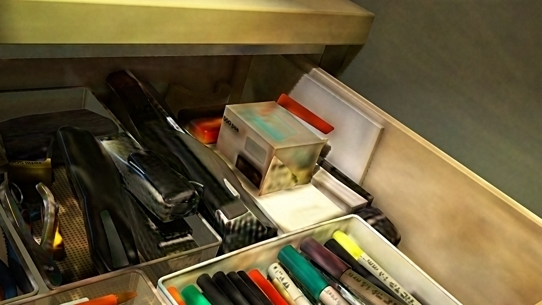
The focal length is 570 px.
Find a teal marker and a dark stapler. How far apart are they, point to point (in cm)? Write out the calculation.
Teal marker: pixel (291, 262), depth ≈ 48.9 cm
Dark stapler: pixel (108, 198), depth ≈ 50.4 cm
Offset across the image ≈ 17.0 cm
Depth offset = 50.4 - 48.9 = 1.5 cm
Total distance = √(offset across the image² + depth offset²) = √(17.0² + 1.5²) = 17.1 cm
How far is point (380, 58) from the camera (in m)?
0.659
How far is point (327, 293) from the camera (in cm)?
46.4
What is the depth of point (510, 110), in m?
0.548
